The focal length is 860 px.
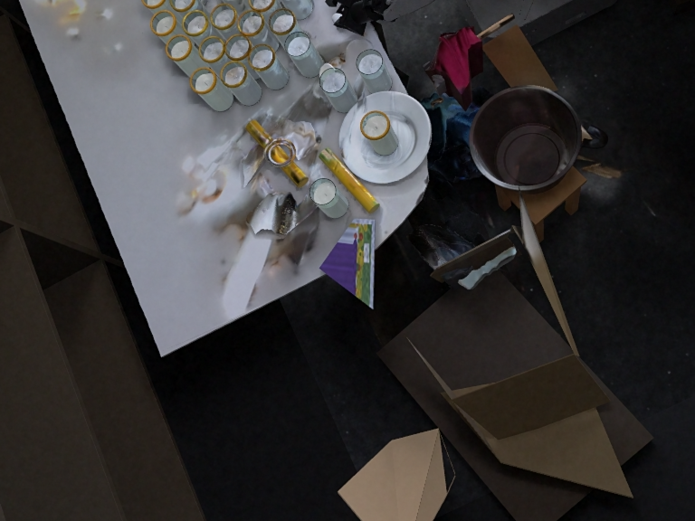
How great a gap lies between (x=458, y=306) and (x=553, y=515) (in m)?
0.702

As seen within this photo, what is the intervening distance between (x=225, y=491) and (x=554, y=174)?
5.026 feet

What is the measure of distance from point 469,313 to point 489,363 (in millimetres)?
171

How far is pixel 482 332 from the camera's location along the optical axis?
9.065ft

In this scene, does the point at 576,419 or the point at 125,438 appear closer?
the point at 576,419

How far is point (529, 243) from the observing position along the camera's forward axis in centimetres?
235.2

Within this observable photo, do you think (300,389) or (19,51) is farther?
(19,51)

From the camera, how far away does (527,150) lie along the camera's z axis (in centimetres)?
259.5

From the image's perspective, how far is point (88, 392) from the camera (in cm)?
285.7

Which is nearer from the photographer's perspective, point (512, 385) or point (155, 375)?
point (512, 385)

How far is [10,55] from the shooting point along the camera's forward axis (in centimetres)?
318.4

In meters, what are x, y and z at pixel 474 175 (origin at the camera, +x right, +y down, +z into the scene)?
(0.429, -0.286, 2.911)

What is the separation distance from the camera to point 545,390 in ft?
7.890

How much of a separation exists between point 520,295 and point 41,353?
1457mm

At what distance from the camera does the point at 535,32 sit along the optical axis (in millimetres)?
2888

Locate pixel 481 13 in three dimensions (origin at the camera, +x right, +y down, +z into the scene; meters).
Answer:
(0.443, -0.817, 2.845)

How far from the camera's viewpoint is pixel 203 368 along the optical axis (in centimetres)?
307.5

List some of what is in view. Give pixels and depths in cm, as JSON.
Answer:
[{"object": "yellow wrapping film roll", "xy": [252, 127], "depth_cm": 233.6}, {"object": "cardboard box", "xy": [518, 418], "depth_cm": 249.3}, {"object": "plain candle jar", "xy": [378, 78], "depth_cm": 221.4}, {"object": "purple green packaging", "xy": [347, 263], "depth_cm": 220.3}, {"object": "metal pot", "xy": [513, 150], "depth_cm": 260.5}]
